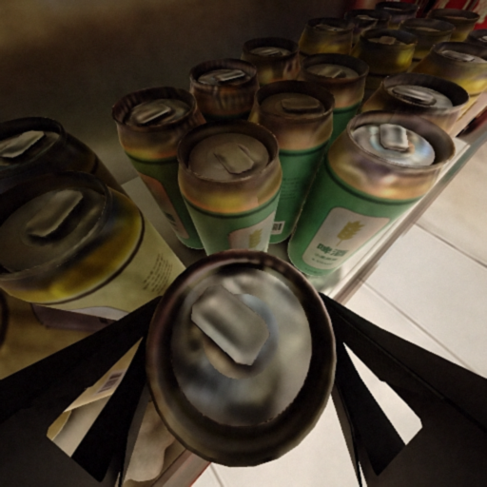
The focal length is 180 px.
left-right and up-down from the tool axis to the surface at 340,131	0.096 meters right, then 0.092 meters up
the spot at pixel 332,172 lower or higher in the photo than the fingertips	higher
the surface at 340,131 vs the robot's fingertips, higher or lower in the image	higher
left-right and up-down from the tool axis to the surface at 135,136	0.064 meters left, then 0.082 meters up
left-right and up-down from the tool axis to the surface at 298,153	0.041 meters right, then 0.073 meters up
